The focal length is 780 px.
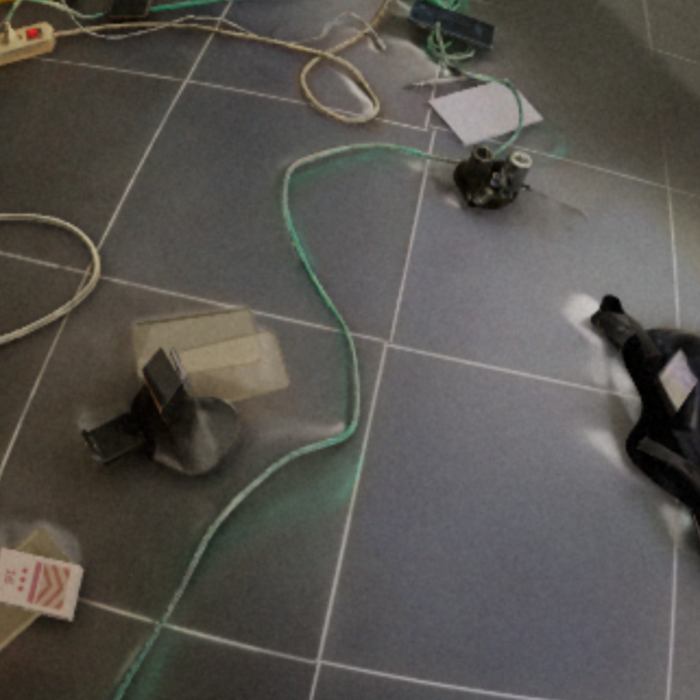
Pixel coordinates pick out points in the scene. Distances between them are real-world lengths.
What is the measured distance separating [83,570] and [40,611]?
7.3 centimetres

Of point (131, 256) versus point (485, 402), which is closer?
point (485, 402)

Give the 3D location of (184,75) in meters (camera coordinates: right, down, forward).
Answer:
(-0.275, -0.449, 1.204)

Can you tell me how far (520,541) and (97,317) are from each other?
0.587m

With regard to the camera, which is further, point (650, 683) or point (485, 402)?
point (485, 402)

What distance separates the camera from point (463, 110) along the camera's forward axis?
3.968ft

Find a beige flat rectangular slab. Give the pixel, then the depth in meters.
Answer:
(256, 376), 0.931 meters

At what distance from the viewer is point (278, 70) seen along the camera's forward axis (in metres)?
1.227

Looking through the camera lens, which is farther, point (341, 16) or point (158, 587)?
point (341, 16)

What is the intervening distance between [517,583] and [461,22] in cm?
96.5

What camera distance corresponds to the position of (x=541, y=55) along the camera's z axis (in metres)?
1.323

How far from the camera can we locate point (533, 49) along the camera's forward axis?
4.367 feet

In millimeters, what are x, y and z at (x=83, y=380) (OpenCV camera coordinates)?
(-324, 39, 911)

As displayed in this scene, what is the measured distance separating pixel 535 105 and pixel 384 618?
0.874m

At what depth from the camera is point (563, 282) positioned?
1056mm

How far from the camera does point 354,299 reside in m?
1.008

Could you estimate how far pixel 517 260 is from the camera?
1068 millimetres

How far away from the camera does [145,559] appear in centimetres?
81.0
